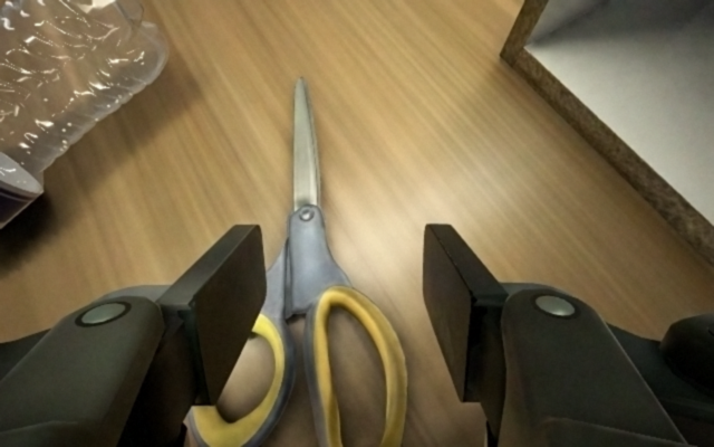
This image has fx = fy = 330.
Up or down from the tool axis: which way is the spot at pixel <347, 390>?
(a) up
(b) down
(b)
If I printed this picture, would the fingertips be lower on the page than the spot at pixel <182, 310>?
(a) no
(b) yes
(a)
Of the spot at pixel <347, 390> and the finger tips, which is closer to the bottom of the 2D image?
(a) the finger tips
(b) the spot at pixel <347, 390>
(b)
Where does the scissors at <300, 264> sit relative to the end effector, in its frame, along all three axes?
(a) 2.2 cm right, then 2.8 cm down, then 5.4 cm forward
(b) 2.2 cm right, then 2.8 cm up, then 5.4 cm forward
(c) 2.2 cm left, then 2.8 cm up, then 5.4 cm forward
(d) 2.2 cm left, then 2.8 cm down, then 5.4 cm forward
(d)
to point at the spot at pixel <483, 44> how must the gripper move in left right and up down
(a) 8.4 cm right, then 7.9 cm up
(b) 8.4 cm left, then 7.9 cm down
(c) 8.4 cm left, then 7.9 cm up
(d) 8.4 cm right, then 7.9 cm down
(a)
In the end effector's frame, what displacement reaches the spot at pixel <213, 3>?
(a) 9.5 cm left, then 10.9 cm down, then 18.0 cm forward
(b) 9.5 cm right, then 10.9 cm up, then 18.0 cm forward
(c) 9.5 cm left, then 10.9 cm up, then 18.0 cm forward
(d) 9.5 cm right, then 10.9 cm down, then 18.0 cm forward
(c)
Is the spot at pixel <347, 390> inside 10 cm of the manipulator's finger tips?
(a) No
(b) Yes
(b)
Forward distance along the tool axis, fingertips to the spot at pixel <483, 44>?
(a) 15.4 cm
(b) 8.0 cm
(a)
